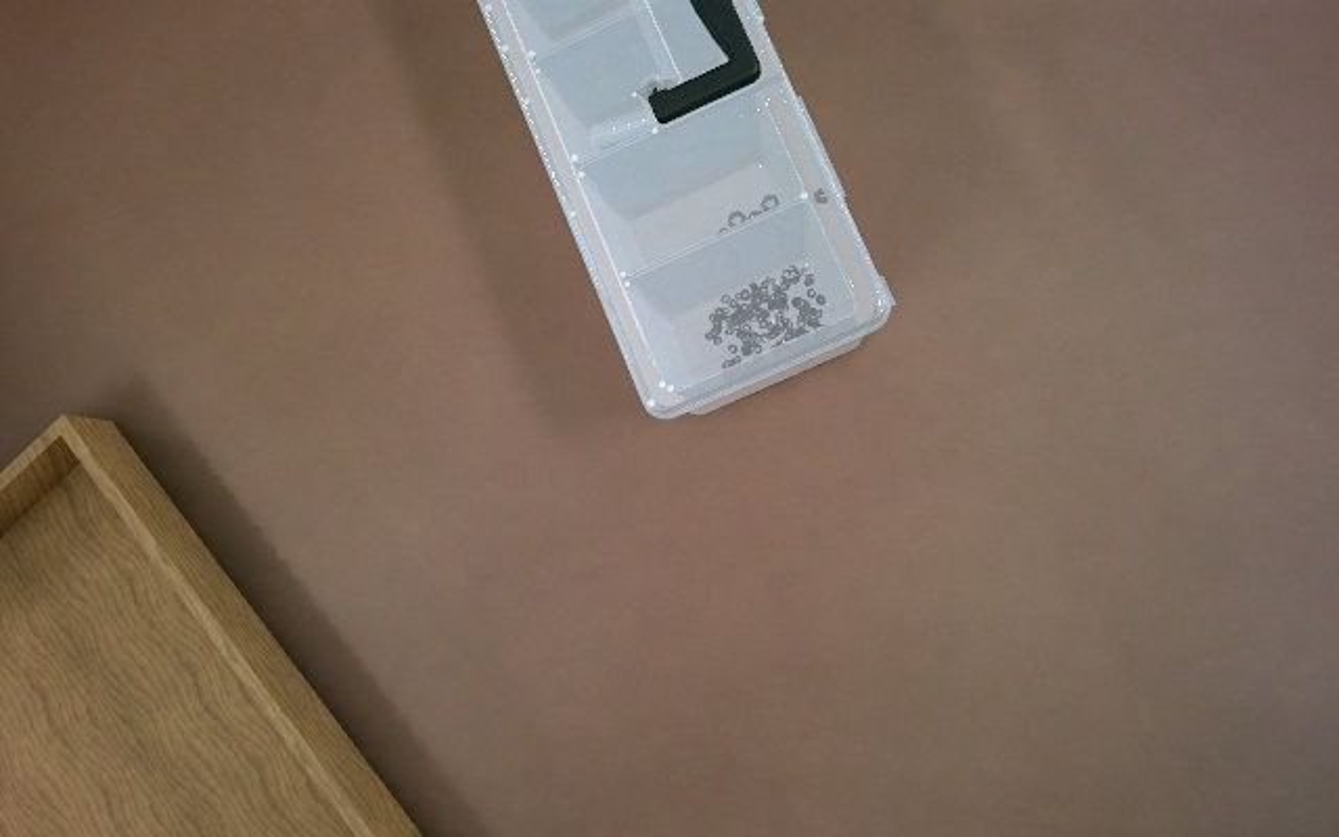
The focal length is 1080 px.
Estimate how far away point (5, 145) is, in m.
0.649
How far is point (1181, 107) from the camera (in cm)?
53.6
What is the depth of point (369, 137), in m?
0.609
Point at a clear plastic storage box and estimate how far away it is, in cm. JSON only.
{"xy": [699, 118], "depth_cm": 45.7}
